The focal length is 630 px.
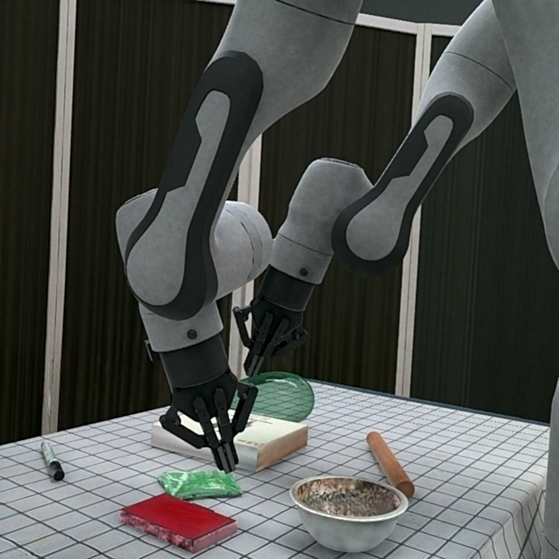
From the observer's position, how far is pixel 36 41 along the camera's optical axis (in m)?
1.520

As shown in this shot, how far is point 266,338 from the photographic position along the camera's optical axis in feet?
3.199

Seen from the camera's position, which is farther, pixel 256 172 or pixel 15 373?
pixel 256 172

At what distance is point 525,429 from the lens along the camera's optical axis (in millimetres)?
1262

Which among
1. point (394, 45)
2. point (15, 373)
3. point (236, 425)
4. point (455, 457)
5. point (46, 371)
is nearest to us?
point (236, 425)

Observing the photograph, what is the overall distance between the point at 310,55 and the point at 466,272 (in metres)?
1.448

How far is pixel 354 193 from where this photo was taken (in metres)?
0.896

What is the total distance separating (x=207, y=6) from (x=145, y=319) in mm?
1240

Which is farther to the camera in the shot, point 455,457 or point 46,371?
point 46,371

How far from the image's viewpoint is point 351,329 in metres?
1.847

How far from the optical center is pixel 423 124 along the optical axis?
0.798 m

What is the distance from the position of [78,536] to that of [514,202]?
159.7 centimetres

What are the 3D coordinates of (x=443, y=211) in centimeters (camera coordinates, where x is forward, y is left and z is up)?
(187.6, -48.7, 20.2)

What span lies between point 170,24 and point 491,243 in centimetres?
110.7

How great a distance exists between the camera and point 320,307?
181.4 cm

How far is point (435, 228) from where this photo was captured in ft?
6.162

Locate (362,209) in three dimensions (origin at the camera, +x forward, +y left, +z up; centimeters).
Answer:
(80.0, -10.5, 8.9)
